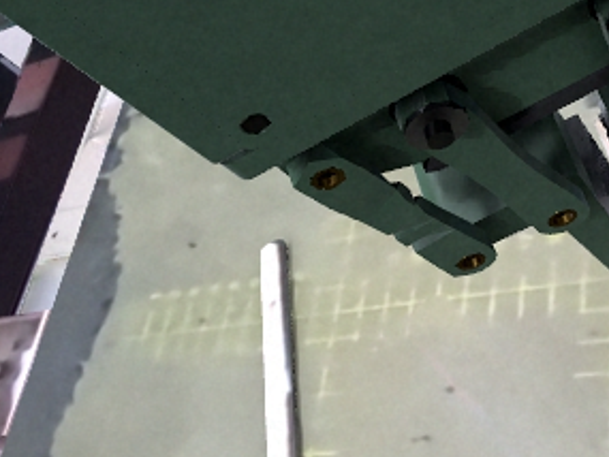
<question>Estimate the depth separation of point (246, 379) relative to point (396, 88). Don't use digits.</question>
<answer>Nine inches</answer>
<question>Estimate the depth separation of the white wooden slat @ (276, 453) relative to point (112, 18). Don't use digits.</question>
<answer>Eight inches</answer>
<question>Estimate the depth separation of point (129, 246) relative to point (597, 447). Don't use digits.</question>
<answer>Seven inches</answer>
<question>Estimate the depth separation of point (422, 396) relative to point (349, 73). Don't use digits.</question>
<answer>Seven inches</answer>
<question>how far apart point (129, 246) and point (422, 396)
Don't use digits.</question>
<answer>Seven inches</answer>
